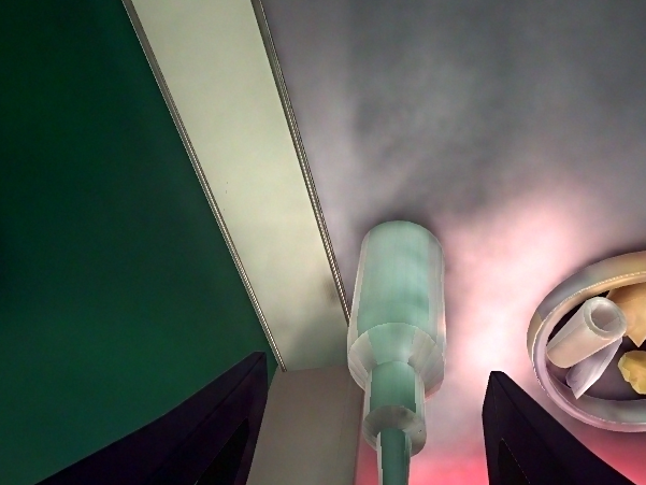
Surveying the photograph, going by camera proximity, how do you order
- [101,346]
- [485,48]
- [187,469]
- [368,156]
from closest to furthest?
1. [187,469]
2. [485,48]
3. [368,156]
4. [101,346]

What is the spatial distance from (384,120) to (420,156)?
0.018 metres

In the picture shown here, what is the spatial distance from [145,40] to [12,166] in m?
0.080

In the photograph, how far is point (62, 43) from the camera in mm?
152

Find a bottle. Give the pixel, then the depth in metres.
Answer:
(397, 288), 0.117 metres

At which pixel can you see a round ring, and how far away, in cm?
(633, 265), 14.3 cm

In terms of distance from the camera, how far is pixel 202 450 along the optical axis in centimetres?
7.4

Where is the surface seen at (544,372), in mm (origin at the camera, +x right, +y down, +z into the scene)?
(92, 53, 171)

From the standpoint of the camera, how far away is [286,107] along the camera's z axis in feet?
0.469

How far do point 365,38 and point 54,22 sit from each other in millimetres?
102

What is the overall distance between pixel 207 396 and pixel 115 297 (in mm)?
141

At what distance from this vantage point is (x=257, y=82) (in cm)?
14.1

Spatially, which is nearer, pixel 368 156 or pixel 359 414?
pixel 368 156

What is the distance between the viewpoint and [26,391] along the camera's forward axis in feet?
0.807

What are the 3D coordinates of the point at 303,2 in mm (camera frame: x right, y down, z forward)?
(-5, -72, 128)

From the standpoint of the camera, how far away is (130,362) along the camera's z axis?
22.4 centimetres

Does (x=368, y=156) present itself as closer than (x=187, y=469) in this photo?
No

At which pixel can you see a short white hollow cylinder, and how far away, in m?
(594, 315), 0.150 m

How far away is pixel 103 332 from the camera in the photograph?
0.217m

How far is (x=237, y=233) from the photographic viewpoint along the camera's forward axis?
171 millimetres
